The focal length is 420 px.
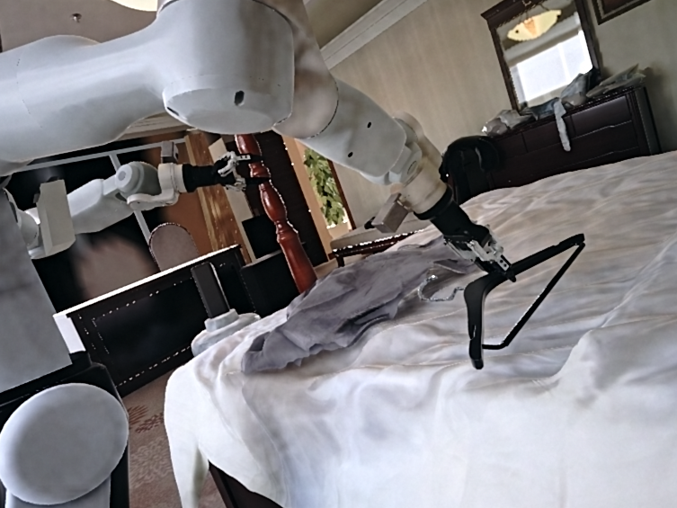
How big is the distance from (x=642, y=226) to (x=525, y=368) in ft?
1.853

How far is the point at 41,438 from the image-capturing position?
0.517 m

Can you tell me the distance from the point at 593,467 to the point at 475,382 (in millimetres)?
159

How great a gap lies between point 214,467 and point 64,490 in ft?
2.048

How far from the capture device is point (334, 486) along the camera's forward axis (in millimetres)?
703

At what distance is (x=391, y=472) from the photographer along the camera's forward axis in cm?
62.3

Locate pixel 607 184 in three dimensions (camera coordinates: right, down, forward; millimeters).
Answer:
(902, -232, 1421)

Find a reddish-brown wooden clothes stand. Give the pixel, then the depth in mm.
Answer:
(289,239), 1622 mm

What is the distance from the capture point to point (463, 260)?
101.6cm

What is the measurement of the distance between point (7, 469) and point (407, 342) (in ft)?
1.843

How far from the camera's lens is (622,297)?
1.967 feet

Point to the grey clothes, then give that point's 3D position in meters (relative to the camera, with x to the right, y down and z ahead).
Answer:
[362, 291], at (0.050, 0.078, 0.871)

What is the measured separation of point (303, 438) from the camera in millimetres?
744

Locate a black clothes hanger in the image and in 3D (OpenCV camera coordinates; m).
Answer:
(475, 320), at (0.181, 0.088, 0.559)

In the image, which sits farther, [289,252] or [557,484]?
[289,252]

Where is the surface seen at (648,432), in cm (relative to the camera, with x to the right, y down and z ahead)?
(25.5, 14.6, 34.8)

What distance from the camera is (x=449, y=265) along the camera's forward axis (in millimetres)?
1018

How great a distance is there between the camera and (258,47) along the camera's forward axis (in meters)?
0.264

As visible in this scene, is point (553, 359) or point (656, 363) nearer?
point (656, 363)

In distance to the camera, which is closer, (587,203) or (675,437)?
(675,437)
